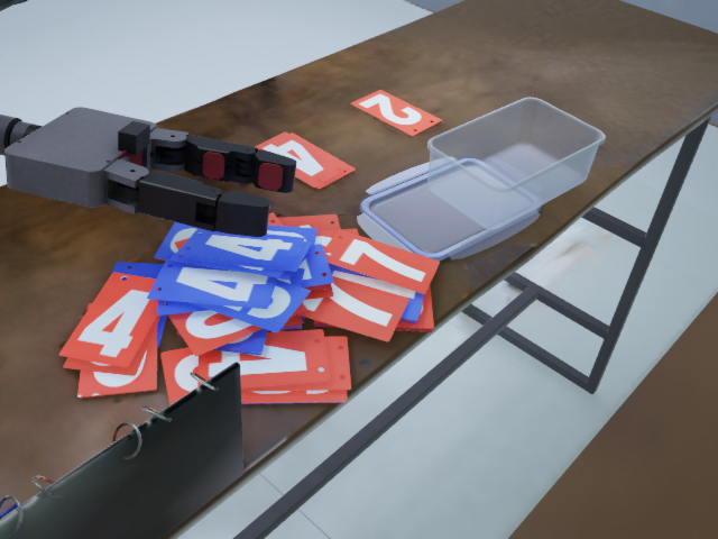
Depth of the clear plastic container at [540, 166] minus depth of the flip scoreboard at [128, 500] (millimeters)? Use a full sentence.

Behind the flip scoreboard at [128, 500], at a greater camera distance, sits the clear plastic container at [540, 166], by 552 mm.

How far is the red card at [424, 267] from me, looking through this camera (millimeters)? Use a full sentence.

The red card at [424, 267] appears at a camera distance of 944 mm.

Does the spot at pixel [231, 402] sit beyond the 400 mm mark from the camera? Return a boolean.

True

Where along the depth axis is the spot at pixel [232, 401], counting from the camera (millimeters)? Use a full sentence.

The camera depth at the spot at pixel [232, 401] is 630 mm.

